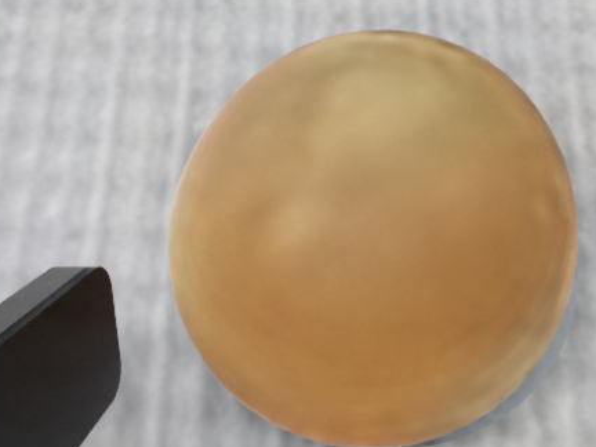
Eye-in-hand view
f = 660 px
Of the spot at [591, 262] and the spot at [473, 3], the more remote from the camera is the spot at [473, 3].
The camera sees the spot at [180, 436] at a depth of 5.1 inches.
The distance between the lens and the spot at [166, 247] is 5.6 inches.
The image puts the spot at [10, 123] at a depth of 6.2 inches.
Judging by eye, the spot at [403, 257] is 3.6 inches from the camera.
